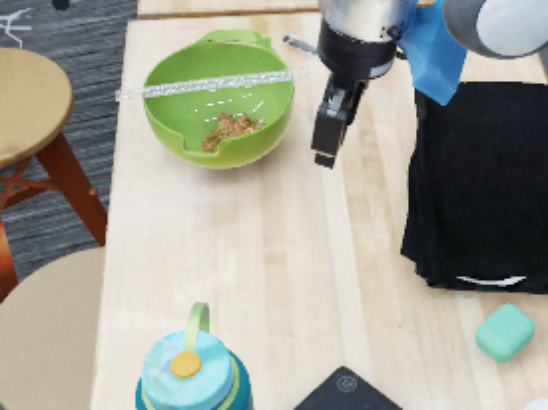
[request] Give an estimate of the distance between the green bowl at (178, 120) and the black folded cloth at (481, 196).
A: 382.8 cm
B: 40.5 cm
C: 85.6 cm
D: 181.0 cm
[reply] B
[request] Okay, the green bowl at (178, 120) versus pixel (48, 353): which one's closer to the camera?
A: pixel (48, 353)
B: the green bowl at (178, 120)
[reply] B
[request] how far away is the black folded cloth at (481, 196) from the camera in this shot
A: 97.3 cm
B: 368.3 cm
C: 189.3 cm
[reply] A
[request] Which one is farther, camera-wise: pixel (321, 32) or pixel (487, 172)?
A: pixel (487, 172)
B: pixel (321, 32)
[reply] A
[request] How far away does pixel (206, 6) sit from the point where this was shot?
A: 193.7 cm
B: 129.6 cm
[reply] B
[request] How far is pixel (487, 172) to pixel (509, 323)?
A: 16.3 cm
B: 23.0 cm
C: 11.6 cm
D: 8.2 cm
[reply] B
